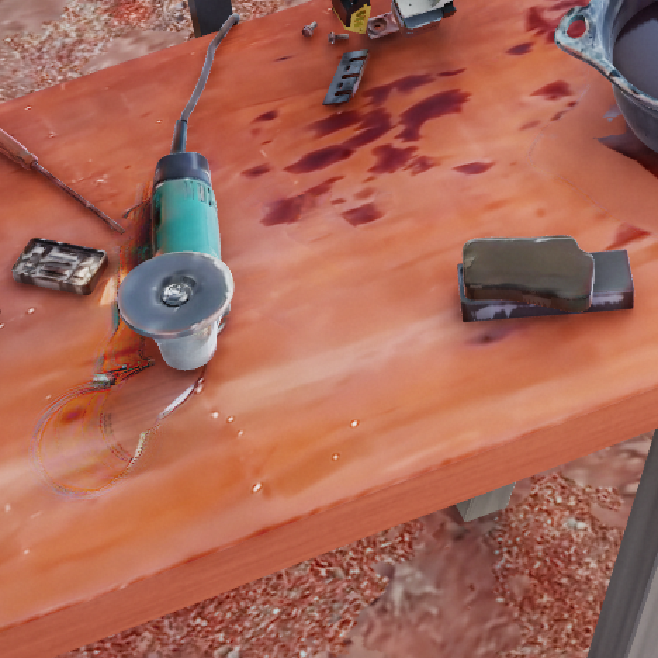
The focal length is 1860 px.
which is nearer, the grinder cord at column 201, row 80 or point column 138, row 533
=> point column 138, row 533
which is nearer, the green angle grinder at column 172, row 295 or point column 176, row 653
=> the green angle grinder at column 172, row 295
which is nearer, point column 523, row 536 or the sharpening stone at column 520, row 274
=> the sharpening stone at column 520, row 274
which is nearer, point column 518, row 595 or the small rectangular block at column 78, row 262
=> the small rectangular block at column 78, row 262
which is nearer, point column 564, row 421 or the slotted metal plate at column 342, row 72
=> point column 564, row 421
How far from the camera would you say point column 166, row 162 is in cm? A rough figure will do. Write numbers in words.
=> one hundred seventy-seven centimetres
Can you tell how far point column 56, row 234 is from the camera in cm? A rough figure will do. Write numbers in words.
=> one hundred seventy-nine centimetres
